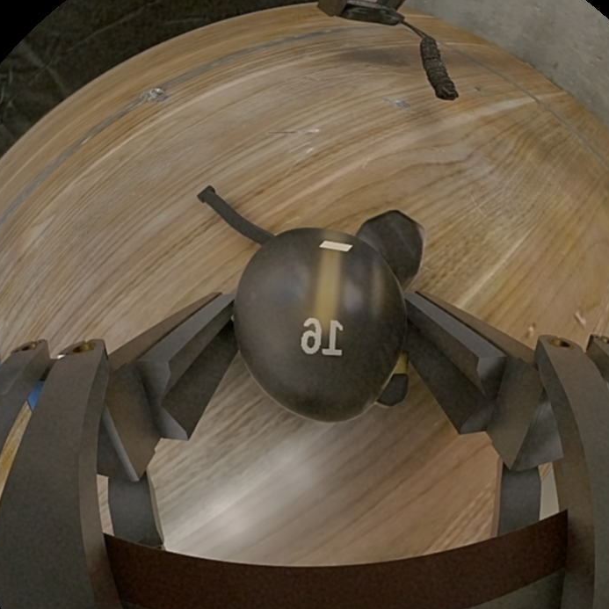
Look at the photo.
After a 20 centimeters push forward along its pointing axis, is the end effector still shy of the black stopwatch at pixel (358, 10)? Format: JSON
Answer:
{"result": false}
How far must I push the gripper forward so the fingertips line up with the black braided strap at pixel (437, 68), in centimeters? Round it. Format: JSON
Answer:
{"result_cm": 6}
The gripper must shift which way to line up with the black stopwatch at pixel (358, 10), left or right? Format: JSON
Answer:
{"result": "right"}
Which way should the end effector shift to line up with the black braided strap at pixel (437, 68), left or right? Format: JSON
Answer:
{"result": "right"}
